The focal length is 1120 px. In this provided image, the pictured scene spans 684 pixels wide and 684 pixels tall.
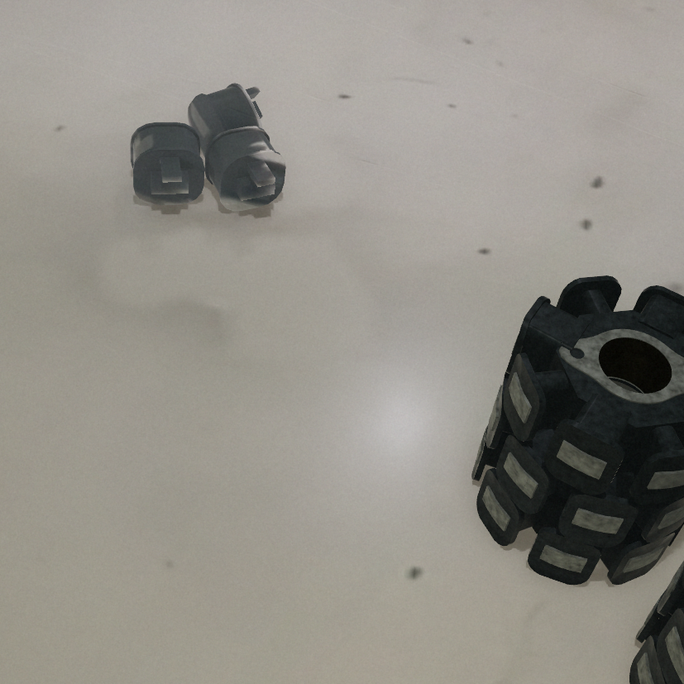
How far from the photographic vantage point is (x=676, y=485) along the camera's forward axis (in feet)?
1.154

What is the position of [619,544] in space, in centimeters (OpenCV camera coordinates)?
(9.6, 7.0, 38.7)

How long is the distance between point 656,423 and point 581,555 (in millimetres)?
60

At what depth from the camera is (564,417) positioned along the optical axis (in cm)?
36.6

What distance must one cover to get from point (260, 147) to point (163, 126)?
0.044m

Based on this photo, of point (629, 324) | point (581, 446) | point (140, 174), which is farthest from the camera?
point (140, 174)

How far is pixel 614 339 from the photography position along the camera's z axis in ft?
1.228

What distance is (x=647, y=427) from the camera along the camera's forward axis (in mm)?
350

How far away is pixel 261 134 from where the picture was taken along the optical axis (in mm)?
502

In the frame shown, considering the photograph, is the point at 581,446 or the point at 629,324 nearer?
the point at 581,446

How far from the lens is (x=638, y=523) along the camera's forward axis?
38.0cm

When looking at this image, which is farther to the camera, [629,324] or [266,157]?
[266,157]

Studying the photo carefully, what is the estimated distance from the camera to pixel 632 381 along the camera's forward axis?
1.275 feet

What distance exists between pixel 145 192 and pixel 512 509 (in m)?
0.221

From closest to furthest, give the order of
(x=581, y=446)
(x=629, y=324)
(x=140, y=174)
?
(x=581, y=446) < (x=629, y=324) < (x=140, y=174)

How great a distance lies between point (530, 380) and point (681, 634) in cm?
8.9

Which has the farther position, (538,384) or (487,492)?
(487,492)

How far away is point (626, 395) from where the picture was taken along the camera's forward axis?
0.357 metres

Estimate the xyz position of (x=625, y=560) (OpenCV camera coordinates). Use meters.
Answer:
(0.098, 0.076, 0.385)

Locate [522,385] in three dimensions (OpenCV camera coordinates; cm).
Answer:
(5.8, 1.4, 36.2)

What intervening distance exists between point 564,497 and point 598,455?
0.043 m

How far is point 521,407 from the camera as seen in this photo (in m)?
0.362

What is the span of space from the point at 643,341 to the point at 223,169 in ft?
0.668
